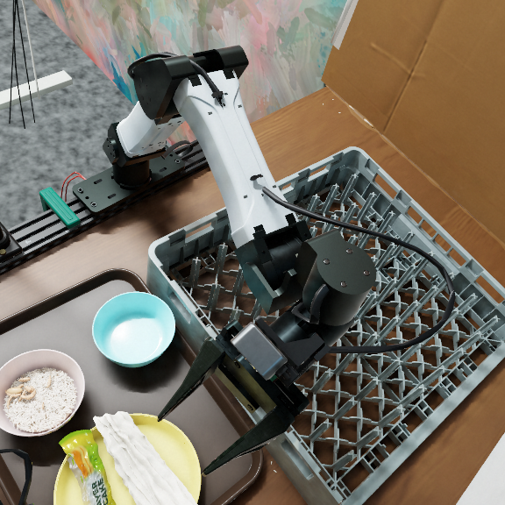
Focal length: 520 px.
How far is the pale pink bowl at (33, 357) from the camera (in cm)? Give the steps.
True size: about 11.6 cm
Opposite edges: (35, 350), (35, 436)
Apparent size = 436 - 350 = 86 px
Distance from the camera = focal length * true size / apparent size = 520 * 11.6 / 86 = 70.1 cm
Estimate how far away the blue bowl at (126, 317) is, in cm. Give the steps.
True size: about 11.7 cm
Opposite edges: (105, 356), (162, 299)
Apparent size = sqrt((162 - 105)^2 + (356 - 299)^2) = 81 px
Distance from the camera = focal length * true size / apparent size = 520 * 11.7 / 81 = 75.1 cm
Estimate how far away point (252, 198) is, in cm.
53.4
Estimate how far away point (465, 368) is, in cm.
92.7
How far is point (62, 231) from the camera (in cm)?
87.7
